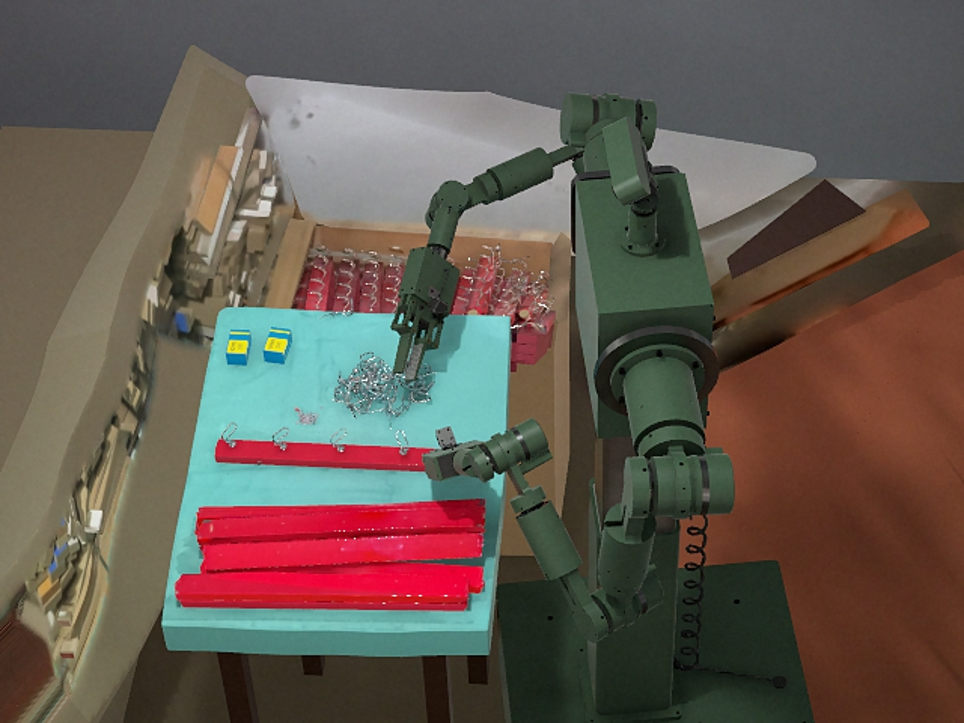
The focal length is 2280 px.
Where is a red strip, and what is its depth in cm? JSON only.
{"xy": [357, 523], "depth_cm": 373.4}
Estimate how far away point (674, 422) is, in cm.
334.1
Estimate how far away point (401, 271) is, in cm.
478.2
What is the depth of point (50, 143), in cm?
521.8
